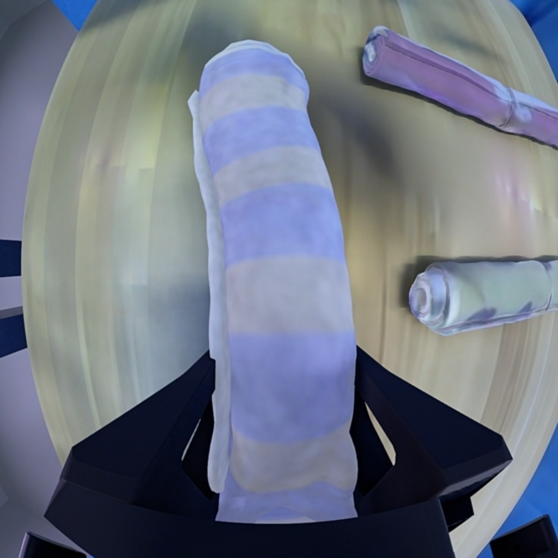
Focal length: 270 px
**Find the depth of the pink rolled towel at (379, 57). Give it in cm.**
12.5

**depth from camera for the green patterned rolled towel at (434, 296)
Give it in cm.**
13.1

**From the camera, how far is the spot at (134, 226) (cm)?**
16.0

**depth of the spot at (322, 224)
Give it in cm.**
8.2

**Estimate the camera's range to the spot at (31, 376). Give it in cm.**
90.7

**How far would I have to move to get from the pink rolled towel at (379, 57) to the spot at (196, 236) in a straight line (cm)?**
16.7

